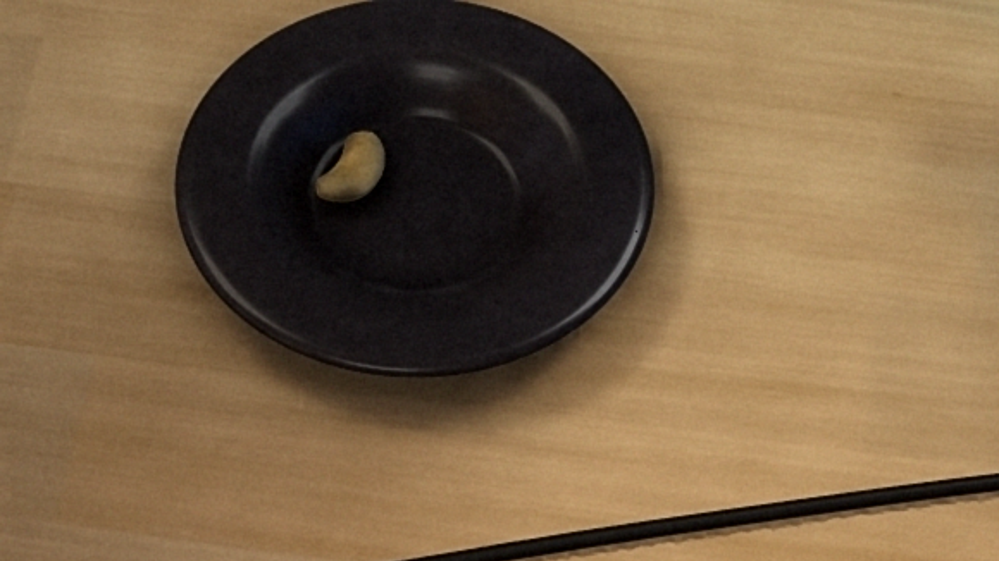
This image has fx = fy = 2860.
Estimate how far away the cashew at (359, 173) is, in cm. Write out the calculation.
Real size ≈ 1.0 cm
Opposite edges: (339, 159), (375, 185)
Size in the image = sqrt((375 - 339)^2 + (185 - 159)^2) = 44 px
Depth = focal length * real size / size in the image = 2860 * 1.0 / 44 = 65.0 cm
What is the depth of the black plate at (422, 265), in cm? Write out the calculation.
Real size ≈ 11.1 cm
Opposite edges: (174, 189), (654, 189)
Size in the image = 654 - 174 = 480 px
Depth = focal length * real size / size in the image = 2860 * 11.1 / 480 = 66.1 cm
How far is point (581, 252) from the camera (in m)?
0.657
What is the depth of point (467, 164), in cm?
68.3
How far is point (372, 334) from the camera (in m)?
0.642
